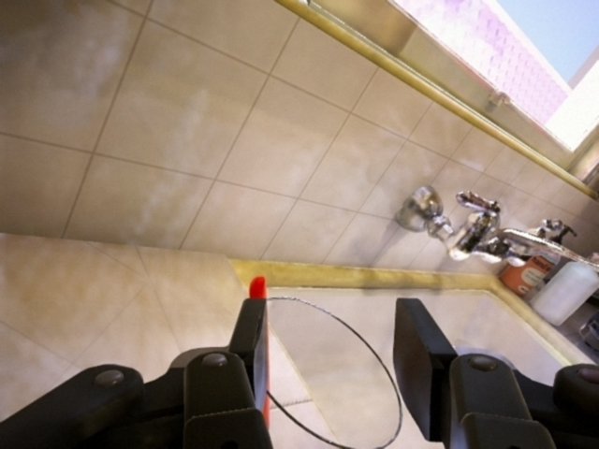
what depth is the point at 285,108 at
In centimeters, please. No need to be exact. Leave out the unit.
41
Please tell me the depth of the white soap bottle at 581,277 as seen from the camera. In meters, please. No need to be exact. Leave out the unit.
0.90
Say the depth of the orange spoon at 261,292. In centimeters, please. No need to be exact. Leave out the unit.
19
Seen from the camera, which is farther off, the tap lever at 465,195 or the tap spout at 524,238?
tap spout
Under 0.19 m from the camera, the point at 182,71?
Nope
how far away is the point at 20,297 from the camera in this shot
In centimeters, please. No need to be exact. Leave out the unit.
31
